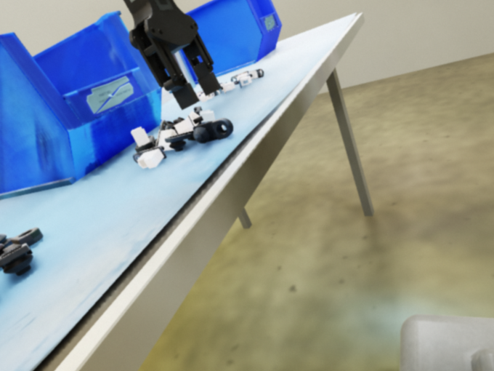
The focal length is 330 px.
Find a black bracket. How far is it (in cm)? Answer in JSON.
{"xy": [17, 262], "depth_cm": 22.5}
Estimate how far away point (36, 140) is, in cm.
41.3
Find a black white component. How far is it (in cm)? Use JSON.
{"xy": [211, 134], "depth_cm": 35.5}
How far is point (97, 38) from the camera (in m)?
0.52
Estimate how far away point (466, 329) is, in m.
0.62
